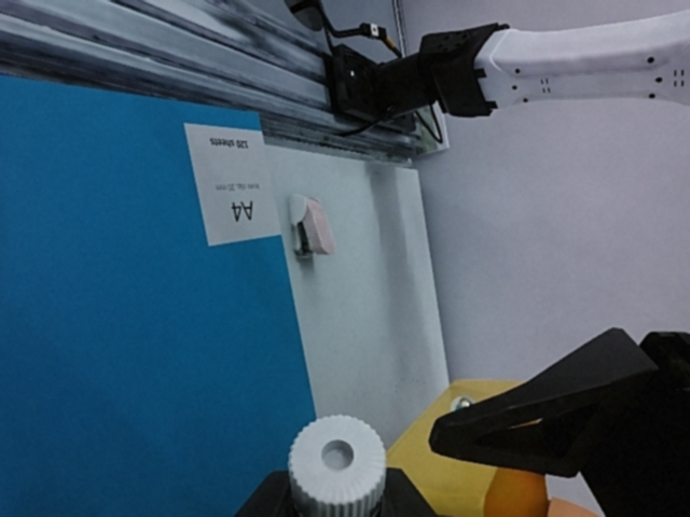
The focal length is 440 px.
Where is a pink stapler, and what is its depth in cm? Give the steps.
Location: (312, 228)
Opposite edges: (291, 226), (328, 223)
Size in pixels = √((328 − 291)² + (226 − 223)²) = 37 px
Physical size ≈ 3.5 cm
Depth = focal length × physical size / size in pixels = 440 × 3.5 / 37 = 41.6 cm
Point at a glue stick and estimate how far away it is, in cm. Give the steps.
Location: (345, 471)
Opposite edges: (288, 465), (385, 465)
Size in pixels = 385 − 288 = 97 px
Physical size ≈ 1.8 cm
Depth = focal length × physical size / size in pixels = 440 × 1.8 / 97 = 8.2 cm
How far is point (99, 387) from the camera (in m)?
0.227
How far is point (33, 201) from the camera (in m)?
0.212
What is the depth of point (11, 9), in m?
0.231
